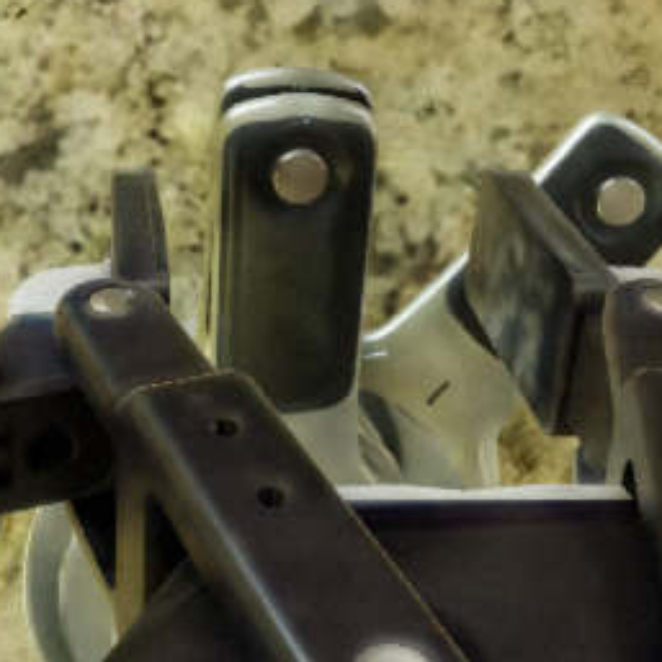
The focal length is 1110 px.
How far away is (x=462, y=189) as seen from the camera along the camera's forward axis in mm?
247

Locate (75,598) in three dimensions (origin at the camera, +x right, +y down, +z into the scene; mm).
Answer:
(-51, 52, 225)

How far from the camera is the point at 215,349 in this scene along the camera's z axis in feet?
0.604

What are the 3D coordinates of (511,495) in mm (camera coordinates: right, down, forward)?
(15, 14, 104)

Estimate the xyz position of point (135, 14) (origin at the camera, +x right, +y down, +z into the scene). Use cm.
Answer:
(-4.0, -6.6, 22.2)

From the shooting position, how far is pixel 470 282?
0.578 feet

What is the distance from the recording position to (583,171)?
0.649 ft

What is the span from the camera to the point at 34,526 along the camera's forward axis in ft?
0.664

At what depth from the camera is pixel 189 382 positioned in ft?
0.327

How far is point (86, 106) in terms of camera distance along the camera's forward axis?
0.226 meters

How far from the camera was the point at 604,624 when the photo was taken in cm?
9.1

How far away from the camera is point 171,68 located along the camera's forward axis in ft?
0.745
